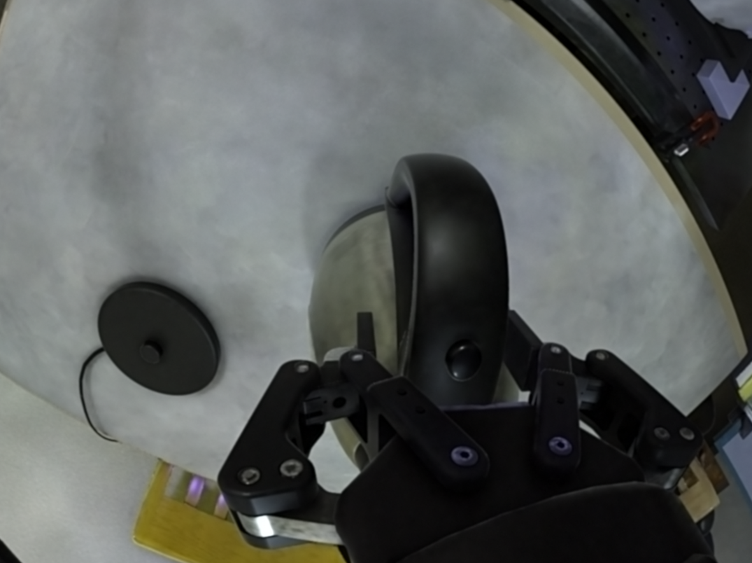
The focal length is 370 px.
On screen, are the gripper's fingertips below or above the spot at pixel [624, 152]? below
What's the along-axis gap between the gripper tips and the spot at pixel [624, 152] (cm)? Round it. 15 centimeters
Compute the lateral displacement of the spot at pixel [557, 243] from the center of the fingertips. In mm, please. right by 159 millimeters
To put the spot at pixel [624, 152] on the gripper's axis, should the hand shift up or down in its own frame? up
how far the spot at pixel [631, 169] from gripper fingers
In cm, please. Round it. 30 centimeters
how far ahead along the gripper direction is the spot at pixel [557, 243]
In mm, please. 170 millimeters
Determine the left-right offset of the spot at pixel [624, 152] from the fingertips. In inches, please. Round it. right by 9 inches
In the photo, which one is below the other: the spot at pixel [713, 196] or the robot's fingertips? the robot's fingertips
